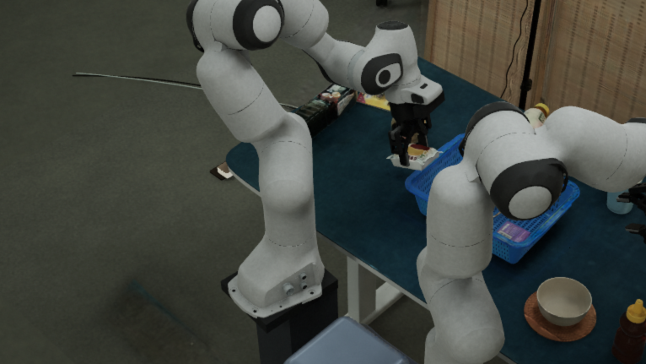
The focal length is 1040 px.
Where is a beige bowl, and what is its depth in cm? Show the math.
Location: (560, 297)
Opposite edges: (537, 301), (592, 301)
Apparent size = 592 - 537 = 55 px
Physical size ≈ 11.9 cm
Distance = focal length * physical size / apparent size = 1040 * 11.9 / 55 = 225.0 cm
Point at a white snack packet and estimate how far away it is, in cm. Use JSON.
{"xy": [422, 153], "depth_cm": 241.4}
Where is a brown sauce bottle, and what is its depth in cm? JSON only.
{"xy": [628, 347], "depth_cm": 214.1}
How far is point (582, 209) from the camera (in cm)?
253.7
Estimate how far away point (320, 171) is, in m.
2.659
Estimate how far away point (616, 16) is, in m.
3.189
